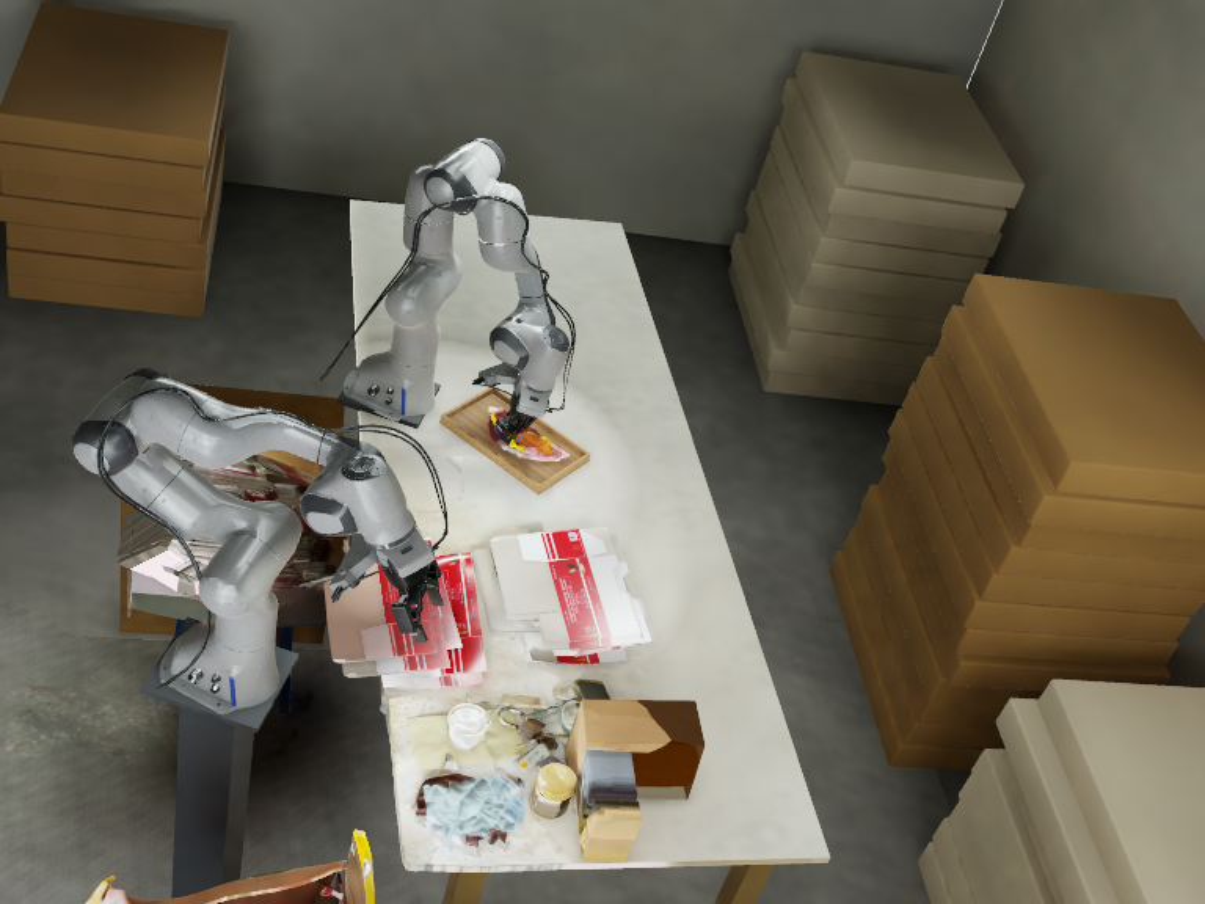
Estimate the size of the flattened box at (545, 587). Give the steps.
Actual size ≈ 24.7 cm
Edge pixels: (502, 593), (614, 580)
Size in the image = √((614 − 502)² + (593 − 580)²) = 113 px
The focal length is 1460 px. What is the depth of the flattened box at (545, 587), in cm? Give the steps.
Distance = focal length × actual size ÷ size in the image = 1460 × 24.7 ÷ 113 = 319.1 cm
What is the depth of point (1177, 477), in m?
3.55
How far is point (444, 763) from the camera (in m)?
2.77
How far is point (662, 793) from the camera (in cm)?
281.3
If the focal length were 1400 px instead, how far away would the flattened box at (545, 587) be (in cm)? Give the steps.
Distance = focal length × actual size ÷ size in the image = 1400 × 24.7 ÷ 113 = 306.0 cm
